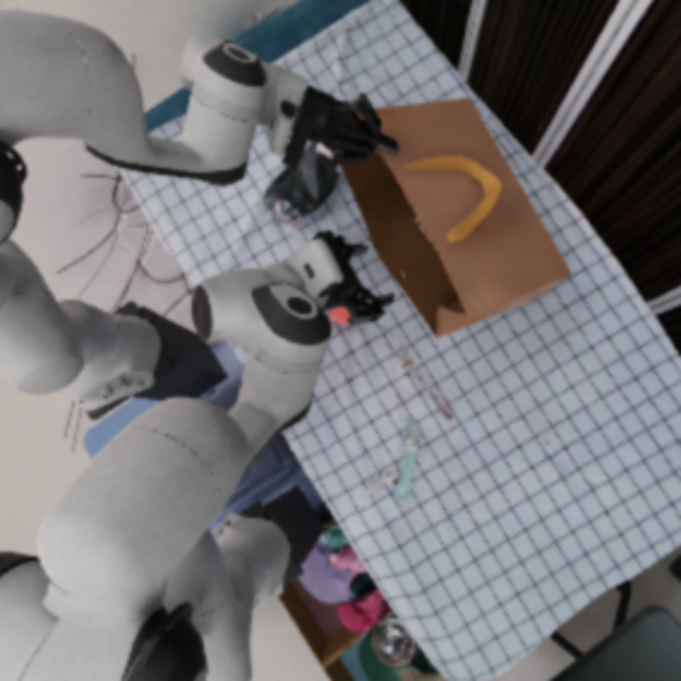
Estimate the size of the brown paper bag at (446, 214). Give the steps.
Physical size ≈ 42.0 cm
Endpoints: (384, 107), (503, 312)
Size in pixels = √((503 - 384)² + (312 - 107)²) = 237 px
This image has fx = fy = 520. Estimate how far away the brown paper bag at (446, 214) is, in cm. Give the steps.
Depth = focal length · physical size / size in pixels = 520 · 42.0 / 237 = 92.2 cm
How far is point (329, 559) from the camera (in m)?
1.482
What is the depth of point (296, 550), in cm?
105.3
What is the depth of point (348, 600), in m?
1.475
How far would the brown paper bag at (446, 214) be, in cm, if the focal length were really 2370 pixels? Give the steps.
Depth = focal length · physical size / size in pixels = 2370 · 42.0 / 237 = 420.0 cm
